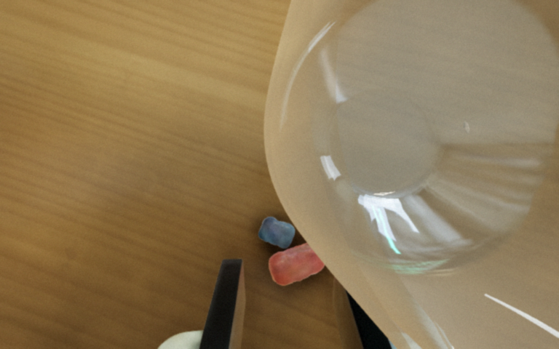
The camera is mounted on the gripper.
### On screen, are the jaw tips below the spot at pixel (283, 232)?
Yes.

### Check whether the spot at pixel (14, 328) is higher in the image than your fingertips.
No.

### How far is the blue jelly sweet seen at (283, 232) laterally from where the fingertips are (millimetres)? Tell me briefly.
Should be 2mm left.

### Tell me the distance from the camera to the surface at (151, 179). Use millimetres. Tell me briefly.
Roughly 128mm from the viewpoint.

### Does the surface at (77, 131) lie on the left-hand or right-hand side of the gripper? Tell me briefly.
My answer: left.

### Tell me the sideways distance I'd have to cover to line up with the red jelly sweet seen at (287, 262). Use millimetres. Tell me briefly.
1mm left, more or less.

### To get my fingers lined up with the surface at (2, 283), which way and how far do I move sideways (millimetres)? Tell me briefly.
Close to 142mm left.

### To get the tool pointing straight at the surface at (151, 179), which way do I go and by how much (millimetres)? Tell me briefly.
About 64mm left and 23mm up.

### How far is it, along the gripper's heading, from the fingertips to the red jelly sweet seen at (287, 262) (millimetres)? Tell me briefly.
Still 8mm.

